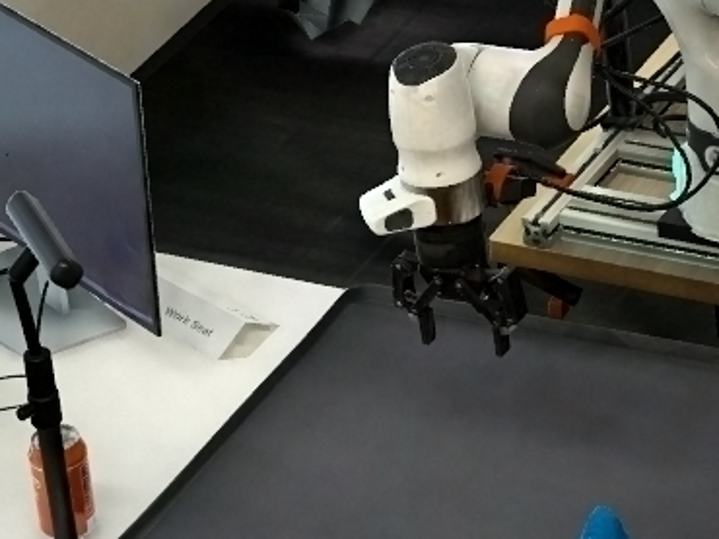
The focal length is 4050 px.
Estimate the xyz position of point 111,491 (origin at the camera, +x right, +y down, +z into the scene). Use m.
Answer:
(-0.280, 0.251, 4.590)

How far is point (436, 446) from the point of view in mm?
4605

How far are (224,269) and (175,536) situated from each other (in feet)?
1.902

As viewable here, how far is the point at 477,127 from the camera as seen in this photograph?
4264mm

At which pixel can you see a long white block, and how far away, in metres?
(226, 335), 4.825 metres

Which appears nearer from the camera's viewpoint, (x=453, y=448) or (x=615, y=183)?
(x=453, y=448)

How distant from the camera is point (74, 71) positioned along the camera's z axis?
4.628m

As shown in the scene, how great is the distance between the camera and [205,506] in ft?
14.896

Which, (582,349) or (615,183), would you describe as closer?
(582,349)

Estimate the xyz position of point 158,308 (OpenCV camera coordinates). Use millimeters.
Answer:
(-231, 45, 4663)

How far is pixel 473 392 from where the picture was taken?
469.7 cm

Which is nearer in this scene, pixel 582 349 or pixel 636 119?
pixel 582 349

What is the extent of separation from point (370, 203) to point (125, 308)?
0.554 metres

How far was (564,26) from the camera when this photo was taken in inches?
166.98

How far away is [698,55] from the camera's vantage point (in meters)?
4.768

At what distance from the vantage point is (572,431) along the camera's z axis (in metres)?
4.608

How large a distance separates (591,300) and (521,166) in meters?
1.256

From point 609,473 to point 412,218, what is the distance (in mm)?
463
